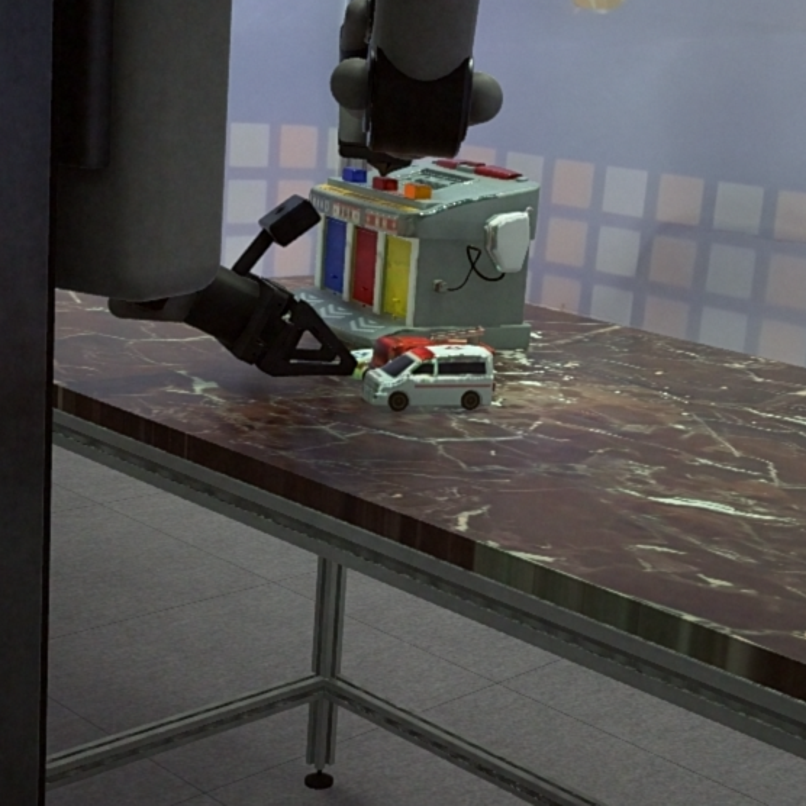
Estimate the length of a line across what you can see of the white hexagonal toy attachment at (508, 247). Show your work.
Actual size ≈ 5.7 cm
Edge pixels: (508, 213), (508, 272)
Size in pixels = 272 − 213 = 59 px
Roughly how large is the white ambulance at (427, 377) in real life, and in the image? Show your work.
Actual size ≈ 10.5 cm
Edge pixels: (363, 379), (492, 376)
Size in pixels = √((492 − 363)² + (379 − 376)²) = 129 px
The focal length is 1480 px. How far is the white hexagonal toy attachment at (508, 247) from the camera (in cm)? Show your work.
Depth = focal length × actual size / size in pixels = 1480 × 5.7 / 59 = 143.0 cm
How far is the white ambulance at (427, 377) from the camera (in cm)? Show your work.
Depth = focal length × actual size / size in pixels = 1480 × 10.5 / 129 = 120.5 cm
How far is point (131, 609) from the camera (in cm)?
268.3
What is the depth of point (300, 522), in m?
1.006
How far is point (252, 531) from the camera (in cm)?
317.2
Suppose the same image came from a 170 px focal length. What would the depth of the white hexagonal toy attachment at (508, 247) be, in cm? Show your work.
Depth = focal length × actual size / size in pixels = 170 × 5.7 / 59 = 16.4 cm
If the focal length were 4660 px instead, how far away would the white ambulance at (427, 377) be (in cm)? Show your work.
Depth = focal length × actual size / size in pixels = 4660 × 10.5 / 129 = 379.3 cm
